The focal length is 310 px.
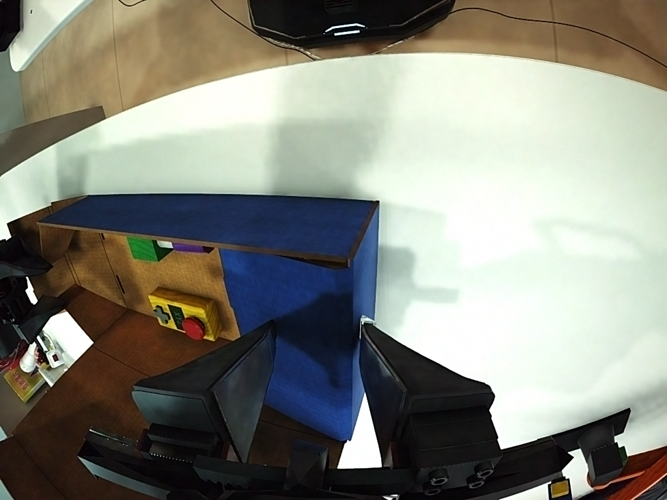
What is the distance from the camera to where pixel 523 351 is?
0.199m

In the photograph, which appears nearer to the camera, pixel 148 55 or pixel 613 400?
pixel 613 400

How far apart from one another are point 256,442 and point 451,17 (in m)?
0.969

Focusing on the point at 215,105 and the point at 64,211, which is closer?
the point at 215,105

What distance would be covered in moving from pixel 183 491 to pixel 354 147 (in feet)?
0.550

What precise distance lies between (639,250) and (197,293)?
0.351 metres

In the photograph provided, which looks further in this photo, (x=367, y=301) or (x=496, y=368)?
(x=496, y=368)

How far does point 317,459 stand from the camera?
2.43 inches

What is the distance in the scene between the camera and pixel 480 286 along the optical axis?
185 mm

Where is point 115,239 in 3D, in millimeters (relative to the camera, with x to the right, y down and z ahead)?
(-220, -11, 263)

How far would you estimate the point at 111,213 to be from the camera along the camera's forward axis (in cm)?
18.6

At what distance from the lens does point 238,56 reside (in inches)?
33.25

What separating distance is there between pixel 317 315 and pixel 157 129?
18.1 cm

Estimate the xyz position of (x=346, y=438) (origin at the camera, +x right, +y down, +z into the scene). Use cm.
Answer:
(0.9, 12.7, 18.3)

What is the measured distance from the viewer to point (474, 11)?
24.17 inches

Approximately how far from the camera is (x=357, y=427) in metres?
0.299

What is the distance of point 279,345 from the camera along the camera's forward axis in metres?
0.162
